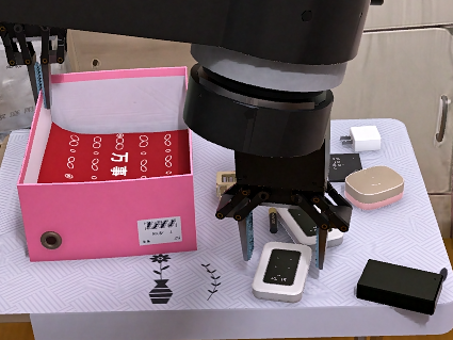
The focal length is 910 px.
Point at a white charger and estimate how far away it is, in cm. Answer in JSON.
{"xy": [358, 136], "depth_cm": 125.9}
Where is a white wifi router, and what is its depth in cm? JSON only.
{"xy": [289, 286], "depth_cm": 100.5}
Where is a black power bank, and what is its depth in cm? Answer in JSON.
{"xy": [414, 287], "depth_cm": 98.8}
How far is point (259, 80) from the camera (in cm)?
42.1
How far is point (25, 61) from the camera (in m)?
1.193
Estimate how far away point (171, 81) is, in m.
1.272
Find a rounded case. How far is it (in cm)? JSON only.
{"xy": [366, 182], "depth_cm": 115.0}
